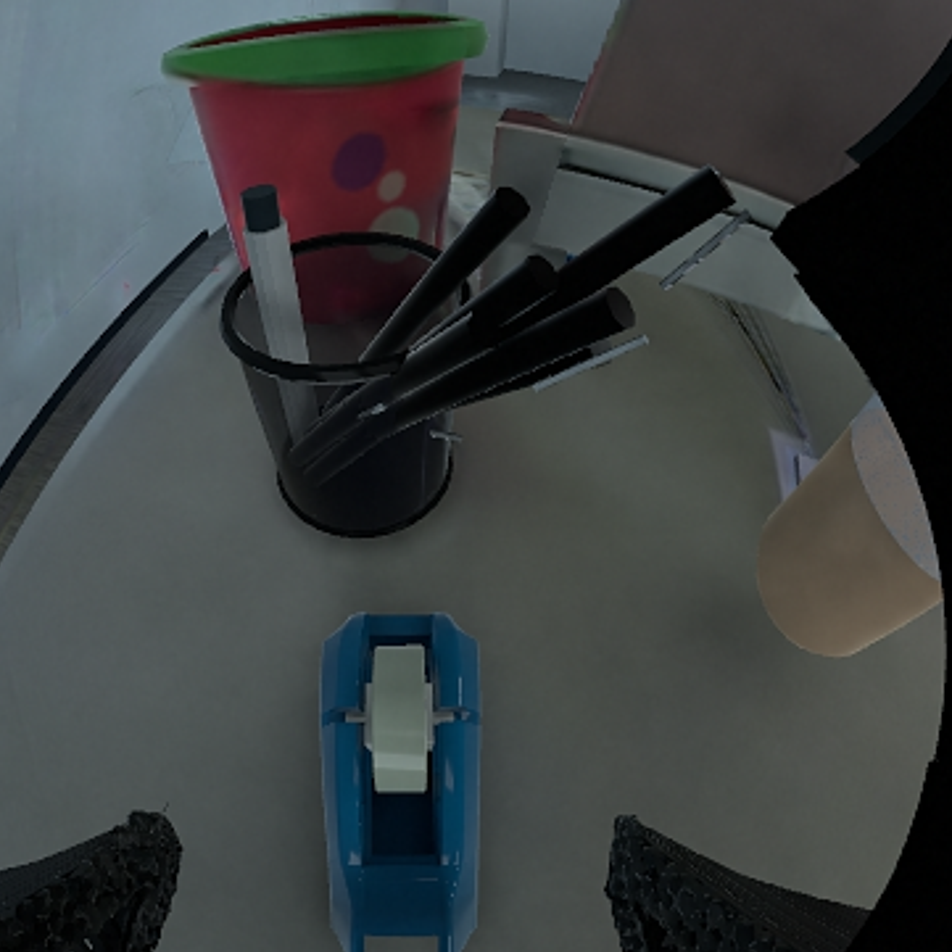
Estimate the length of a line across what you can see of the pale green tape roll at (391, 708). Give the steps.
Real span ≈ 1.4 cm
Edge pixels: (371, 718), (427, 718)
Span in the image = 427 − 371 = 56 px
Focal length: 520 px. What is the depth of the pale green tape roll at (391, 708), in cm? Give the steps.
Distance from the camera = focal length × real span ÷ span in the image = 520 × 1.4 ÷ 56 = 13.0 cm
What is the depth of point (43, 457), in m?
1.220
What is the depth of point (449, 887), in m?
0.122
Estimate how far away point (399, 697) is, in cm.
12.8
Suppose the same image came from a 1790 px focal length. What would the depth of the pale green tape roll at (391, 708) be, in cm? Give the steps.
Distance from the camera = focal length × real span ÷ span in the image = 1790 × 1.4 ÷ 56 = 44.8 cm
